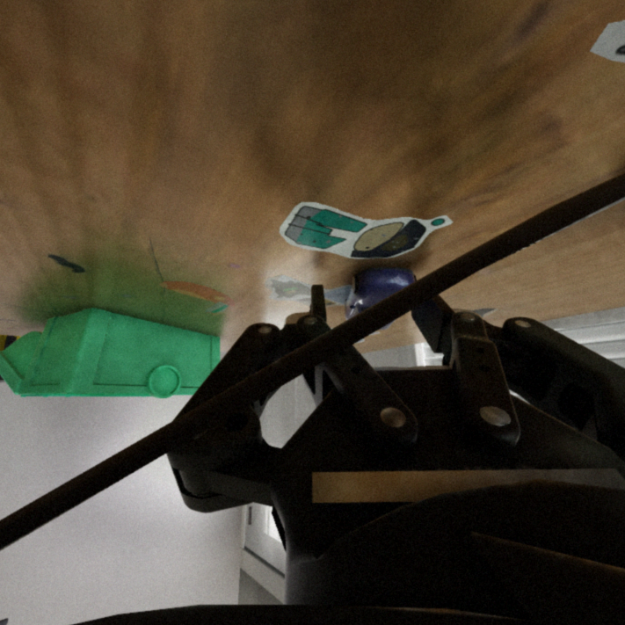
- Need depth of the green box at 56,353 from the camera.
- The camera is 21.8 cm from the green box at 56,353.
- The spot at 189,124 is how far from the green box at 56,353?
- Estimated: 23.1 cm.
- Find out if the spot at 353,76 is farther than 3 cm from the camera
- yes
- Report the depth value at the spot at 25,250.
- Roughly 13.1 cm from the viewpoint.
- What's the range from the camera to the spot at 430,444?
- Around 7.2 cm.
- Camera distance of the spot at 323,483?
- That's 6.2 cm.
